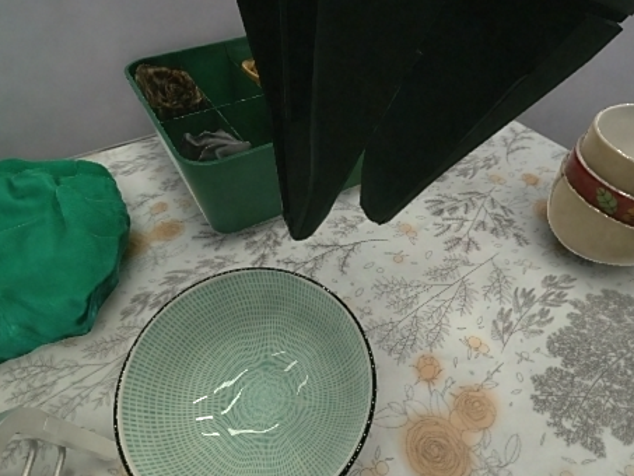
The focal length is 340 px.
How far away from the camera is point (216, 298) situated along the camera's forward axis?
18.1 centimetres

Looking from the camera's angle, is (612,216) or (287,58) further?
(612,216)

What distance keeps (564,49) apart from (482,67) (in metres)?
0.02

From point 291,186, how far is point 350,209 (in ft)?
0.85

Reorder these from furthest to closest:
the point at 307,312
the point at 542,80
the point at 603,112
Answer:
1. the point at 603,112
2. the point at 307,312
3. the point at 542,80

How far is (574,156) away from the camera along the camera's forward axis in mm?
293

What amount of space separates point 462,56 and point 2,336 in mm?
320

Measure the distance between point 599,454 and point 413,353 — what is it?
12.7 centimetres

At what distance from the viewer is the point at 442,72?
0.11m

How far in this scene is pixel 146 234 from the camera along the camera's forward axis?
1.119ft

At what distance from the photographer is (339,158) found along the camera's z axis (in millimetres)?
85

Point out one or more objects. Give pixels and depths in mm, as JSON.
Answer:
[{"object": "pale green bowl", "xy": [241, 403], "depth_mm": 176}, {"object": "green cloth", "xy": [10, 247], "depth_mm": 255}, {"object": "beige bowl", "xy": [606, 235], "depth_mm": 273}]

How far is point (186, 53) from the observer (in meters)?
0.44

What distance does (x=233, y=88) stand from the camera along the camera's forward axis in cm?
48.4

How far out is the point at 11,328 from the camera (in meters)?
0.23

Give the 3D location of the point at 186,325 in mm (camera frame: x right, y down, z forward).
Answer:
(-70, 49, 175)

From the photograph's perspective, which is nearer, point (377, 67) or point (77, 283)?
point (377, 67)

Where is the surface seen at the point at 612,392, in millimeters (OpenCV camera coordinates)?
(208, 112, 232)
